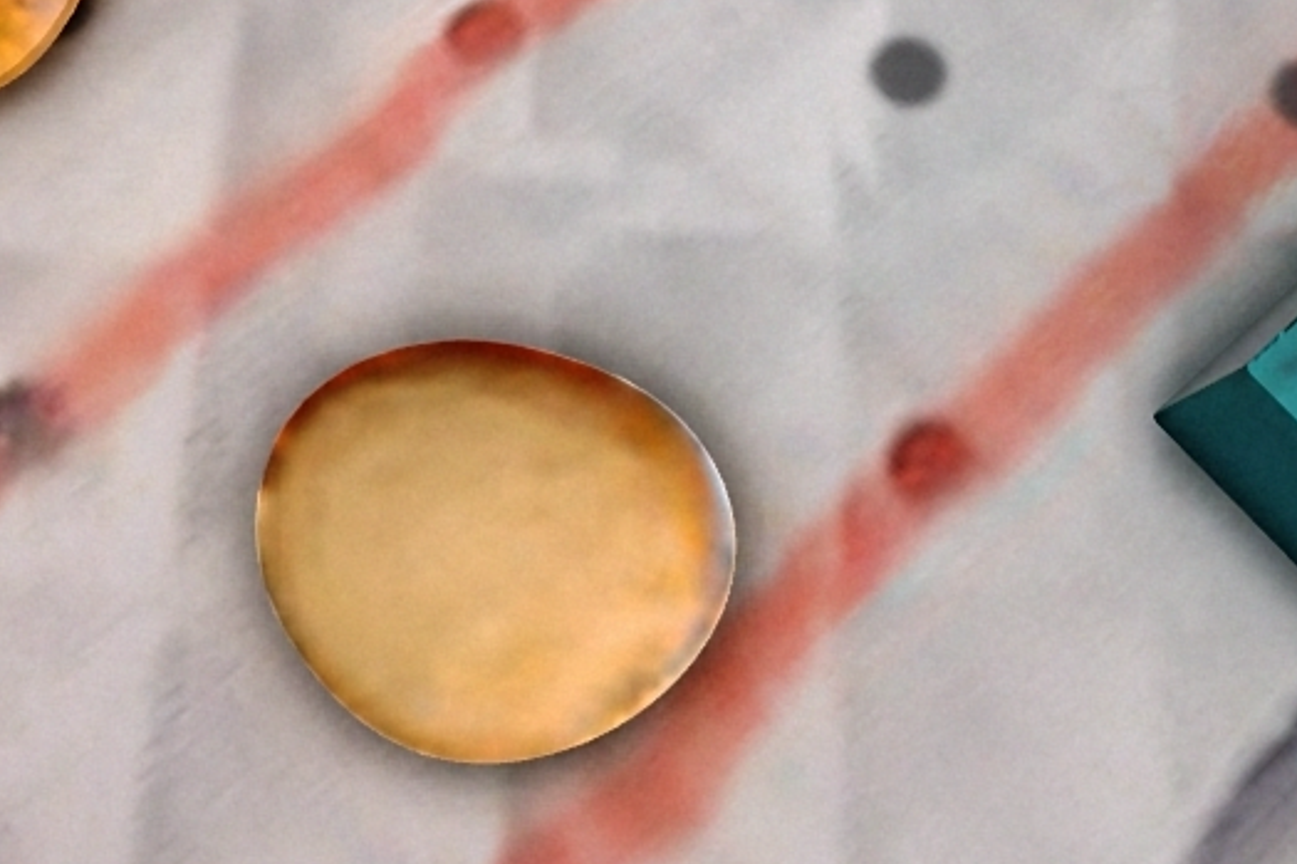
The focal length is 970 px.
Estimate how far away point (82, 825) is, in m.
0.089
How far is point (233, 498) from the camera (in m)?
0.096
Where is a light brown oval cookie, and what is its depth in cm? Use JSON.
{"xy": [429, 550], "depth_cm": 8.6}
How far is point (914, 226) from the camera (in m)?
0.105
